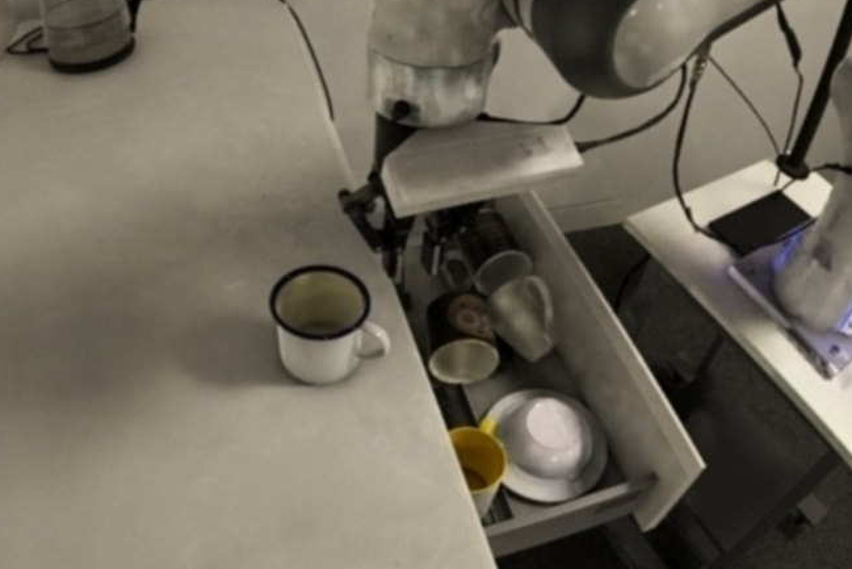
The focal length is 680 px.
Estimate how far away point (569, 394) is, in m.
0.86
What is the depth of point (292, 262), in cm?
77.5
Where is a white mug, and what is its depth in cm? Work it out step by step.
Position in the image: (318, 348)
Opposite edges: (300, 267), (346, 375)
Size in the image = sqrt((346 - 300)**2 + (375 - 267)**2) = 117 px
Physical size ~ 11.3 cm
Distance = focal length * physical size / size in the image = 680 * 11.3 / 117 = 65.7 cm
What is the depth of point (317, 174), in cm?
90.0
